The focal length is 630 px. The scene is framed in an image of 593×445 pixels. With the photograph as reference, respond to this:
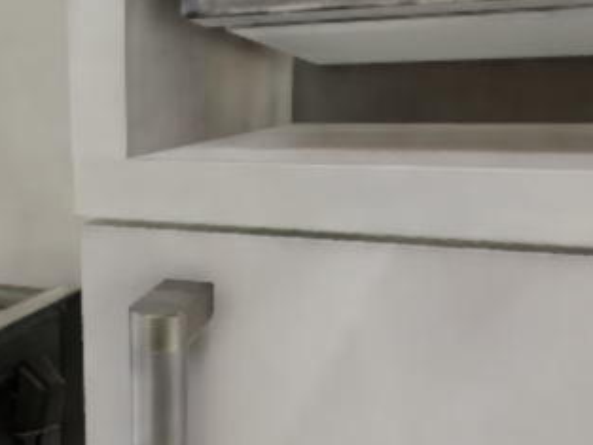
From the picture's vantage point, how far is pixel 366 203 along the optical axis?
0.581 ft

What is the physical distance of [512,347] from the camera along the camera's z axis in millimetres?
182

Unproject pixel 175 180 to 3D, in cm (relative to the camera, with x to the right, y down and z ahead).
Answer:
(-3.8, -1.3, 18.2)

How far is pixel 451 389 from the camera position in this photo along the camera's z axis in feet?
0.609

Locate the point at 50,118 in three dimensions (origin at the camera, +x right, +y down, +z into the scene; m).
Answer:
(-0.244, -0.104, 0.571)

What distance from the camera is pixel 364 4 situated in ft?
0.593

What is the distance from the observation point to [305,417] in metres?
0.192

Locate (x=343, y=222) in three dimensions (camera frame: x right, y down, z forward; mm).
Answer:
(9, 0, 179)

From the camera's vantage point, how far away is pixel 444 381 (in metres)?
0.185

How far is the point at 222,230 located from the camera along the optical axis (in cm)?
18.9

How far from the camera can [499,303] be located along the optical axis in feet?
0.592

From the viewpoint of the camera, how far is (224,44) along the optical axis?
29.7 cm

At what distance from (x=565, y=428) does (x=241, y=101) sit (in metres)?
0.221
